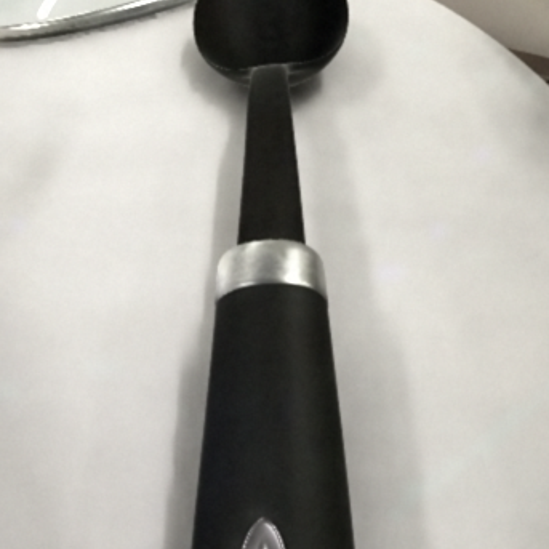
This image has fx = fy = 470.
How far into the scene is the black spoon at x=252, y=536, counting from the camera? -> About 62 millimeters.
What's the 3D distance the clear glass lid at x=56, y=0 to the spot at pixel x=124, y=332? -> Straight line: 231 millimeters.
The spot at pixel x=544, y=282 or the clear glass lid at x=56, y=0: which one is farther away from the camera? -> That's the clear glass lid at x=56, y=0.
